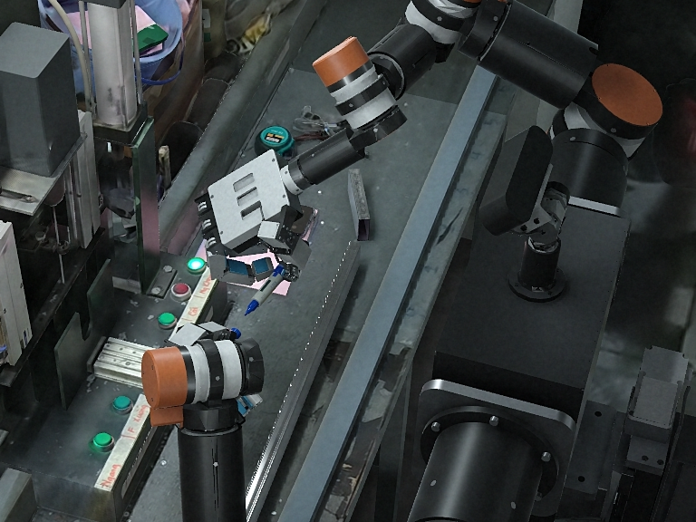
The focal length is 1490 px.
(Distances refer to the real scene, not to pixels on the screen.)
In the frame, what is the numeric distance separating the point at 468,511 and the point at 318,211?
943 mm

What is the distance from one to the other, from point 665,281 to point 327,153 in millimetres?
1947

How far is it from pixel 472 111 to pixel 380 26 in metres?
0.32

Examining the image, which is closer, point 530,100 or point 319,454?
point 319,454

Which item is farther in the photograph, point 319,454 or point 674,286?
point 674,286

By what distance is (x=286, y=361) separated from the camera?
2260 mm

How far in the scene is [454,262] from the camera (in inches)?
147.88

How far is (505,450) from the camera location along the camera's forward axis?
5.625ft

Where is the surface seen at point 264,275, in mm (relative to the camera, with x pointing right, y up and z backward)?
(-120, -21, -2131)

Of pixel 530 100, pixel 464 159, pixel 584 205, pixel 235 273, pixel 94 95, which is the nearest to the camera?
pixel 584 205

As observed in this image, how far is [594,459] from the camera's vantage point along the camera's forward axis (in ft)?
6.57

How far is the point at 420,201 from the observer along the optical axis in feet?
8.20

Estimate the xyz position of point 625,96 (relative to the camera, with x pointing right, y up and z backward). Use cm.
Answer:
(40.3, 23.8, -215.7)

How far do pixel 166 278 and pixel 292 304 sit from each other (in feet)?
0.70

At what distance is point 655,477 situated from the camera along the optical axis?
1911 mm

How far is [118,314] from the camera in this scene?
220.5 cm

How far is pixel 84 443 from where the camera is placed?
203.4 cm

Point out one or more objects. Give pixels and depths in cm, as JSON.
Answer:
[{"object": "long grey strip", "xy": [411, 243], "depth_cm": 242.6}, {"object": "marker", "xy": [264, 295], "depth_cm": 208.7}]
